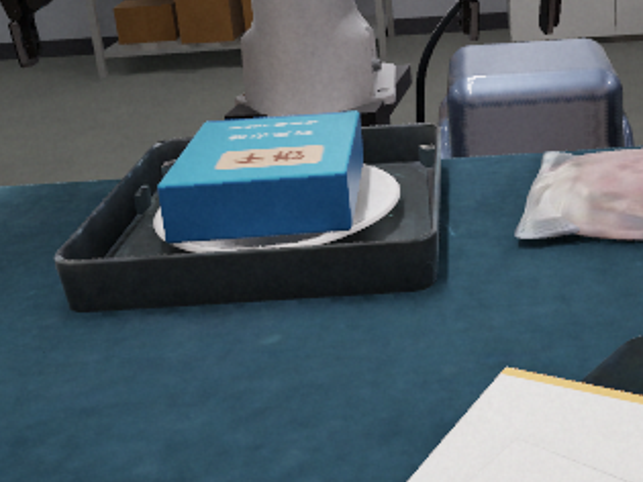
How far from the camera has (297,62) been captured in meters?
1.114

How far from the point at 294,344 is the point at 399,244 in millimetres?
102

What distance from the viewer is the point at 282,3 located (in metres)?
1.094

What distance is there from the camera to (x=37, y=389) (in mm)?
713

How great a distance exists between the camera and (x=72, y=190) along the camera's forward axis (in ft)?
3.476

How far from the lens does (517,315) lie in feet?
2.333

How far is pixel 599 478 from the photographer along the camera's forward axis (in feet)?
1.699

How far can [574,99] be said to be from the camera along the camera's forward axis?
3.774 feet

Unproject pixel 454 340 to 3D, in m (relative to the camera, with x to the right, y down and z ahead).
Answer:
(0.089, 0.066, 0.693)

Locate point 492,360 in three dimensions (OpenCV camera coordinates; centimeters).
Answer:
(11.0, 7.7, 66.3)

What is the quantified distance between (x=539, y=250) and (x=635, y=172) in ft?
0.416

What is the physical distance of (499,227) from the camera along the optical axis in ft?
2.791

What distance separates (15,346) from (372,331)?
0.249 meters

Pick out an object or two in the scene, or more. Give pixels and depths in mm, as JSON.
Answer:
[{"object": "blue cookie box", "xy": [317, 178], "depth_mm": 807}]
